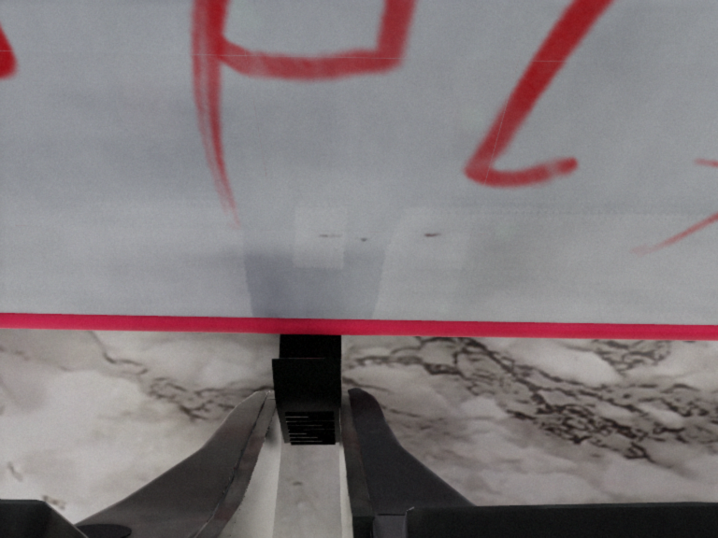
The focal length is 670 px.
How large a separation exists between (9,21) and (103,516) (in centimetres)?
5.7

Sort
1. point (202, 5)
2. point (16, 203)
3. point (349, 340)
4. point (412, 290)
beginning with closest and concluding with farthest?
point (202, 5), point (16, 203), point (412, 290), point (349, 340)

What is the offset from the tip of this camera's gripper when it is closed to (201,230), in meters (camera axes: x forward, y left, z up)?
(-0.035, 0.014, 0.030)

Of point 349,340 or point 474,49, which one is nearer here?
point 474,49

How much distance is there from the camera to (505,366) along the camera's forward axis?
16.5cm

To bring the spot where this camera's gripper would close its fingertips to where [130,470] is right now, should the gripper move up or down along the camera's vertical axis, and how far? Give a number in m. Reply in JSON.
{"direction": "down", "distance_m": 0.027}

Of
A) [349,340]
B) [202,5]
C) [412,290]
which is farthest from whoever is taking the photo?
[349,340]

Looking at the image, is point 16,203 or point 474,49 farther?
point 16,203

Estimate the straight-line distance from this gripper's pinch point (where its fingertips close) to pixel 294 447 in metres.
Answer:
0.04

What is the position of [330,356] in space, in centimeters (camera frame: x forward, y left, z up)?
(13.4, 0.6, -1.7)

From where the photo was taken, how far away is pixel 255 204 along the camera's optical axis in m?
0.10

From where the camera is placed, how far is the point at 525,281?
4.53 inches

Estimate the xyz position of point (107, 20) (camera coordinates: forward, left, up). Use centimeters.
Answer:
(7.0, 2.6, 2.6)

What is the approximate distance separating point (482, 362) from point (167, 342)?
0.08m

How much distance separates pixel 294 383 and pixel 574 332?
0.05 meters

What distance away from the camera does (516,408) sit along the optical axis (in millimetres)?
168

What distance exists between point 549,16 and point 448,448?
12.4 cm

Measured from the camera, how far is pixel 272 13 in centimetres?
6.9

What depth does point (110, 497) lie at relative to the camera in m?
0.17

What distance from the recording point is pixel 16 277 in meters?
0.12

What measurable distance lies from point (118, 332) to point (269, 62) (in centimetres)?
10.7

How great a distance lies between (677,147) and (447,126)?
30 mm

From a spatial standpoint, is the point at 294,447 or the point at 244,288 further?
the point at 294,447

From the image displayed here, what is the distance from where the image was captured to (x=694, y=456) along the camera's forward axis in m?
0.17

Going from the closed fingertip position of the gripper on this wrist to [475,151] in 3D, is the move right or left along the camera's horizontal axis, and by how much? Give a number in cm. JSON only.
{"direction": "right", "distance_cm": 2.5}

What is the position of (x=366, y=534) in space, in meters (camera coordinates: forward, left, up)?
(0.078, -0.001, -0.031)

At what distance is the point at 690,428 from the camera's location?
17.0cm
